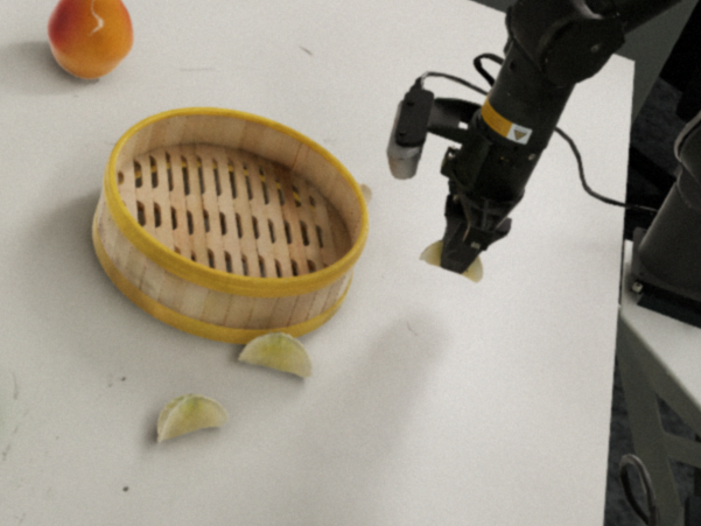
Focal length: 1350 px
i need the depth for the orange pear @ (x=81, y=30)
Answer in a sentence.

I'd estimate 1.2 m.

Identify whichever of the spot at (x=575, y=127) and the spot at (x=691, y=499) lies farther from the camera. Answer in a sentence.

It's the spot at (x=575, y=127).

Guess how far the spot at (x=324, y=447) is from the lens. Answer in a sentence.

I'd say 1.0 m.

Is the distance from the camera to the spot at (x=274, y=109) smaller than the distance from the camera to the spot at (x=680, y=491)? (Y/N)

Y

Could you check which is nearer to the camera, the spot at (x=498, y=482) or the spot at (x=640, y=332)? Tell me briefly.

The spot at (x=498, y=482), by the look of it.

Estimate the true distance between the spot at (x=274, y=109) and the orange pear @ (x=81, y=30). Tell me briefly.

roughly 0.2 m

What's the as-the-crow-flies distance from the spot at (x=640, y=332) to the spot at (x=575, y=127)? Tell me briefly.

Straight line: 0.3 m.

